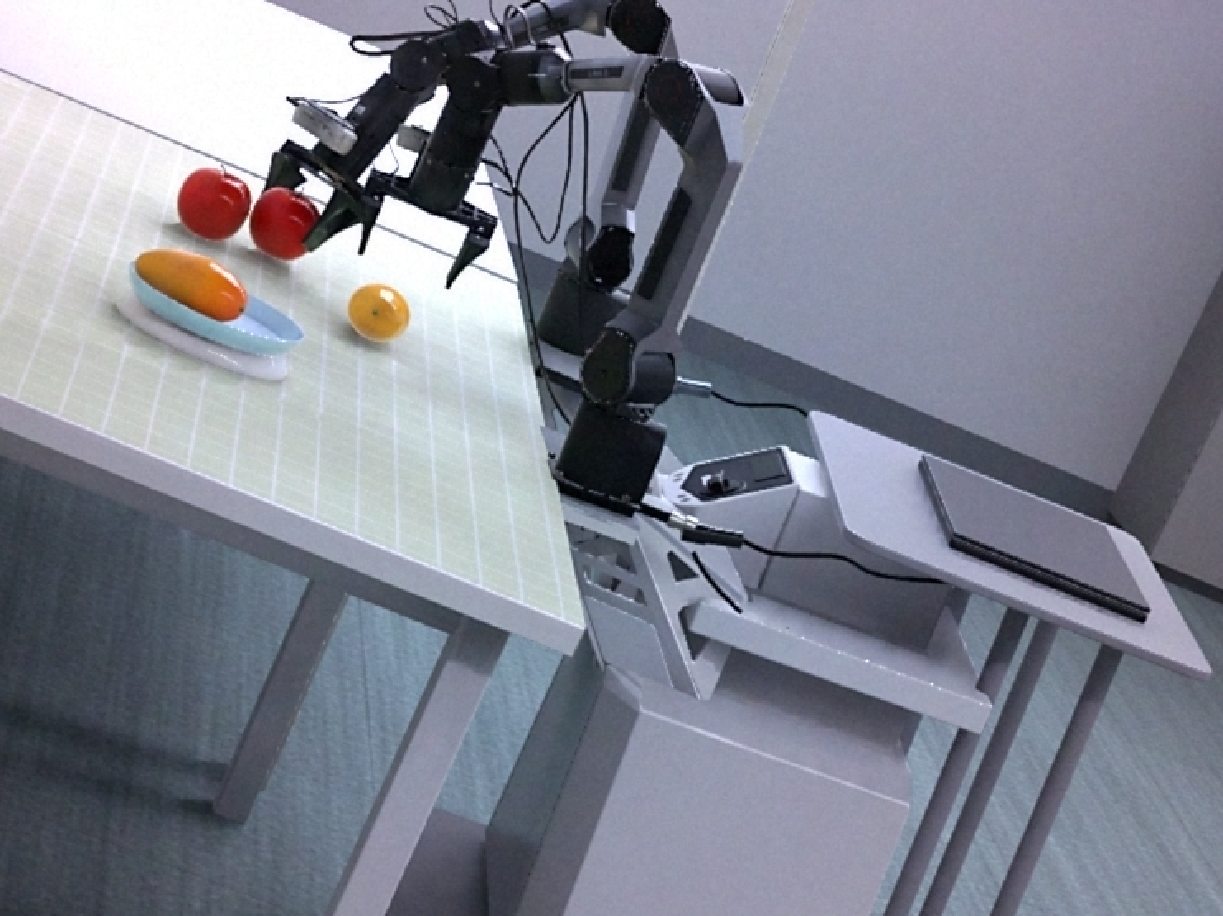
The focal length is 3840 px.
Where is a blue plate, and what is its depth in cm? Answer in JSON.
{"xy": [269, 339], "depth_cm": 368.8}
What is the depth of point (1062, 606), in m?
4.01
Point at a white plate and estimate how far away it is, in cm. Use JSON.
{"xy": [149, 317], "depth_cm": 369.4}
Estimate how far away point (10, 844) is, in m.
4.43
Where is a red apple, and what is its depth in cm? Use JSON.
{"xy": [271, 213], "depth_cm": 422.1}
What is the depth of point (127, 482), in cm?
335.5
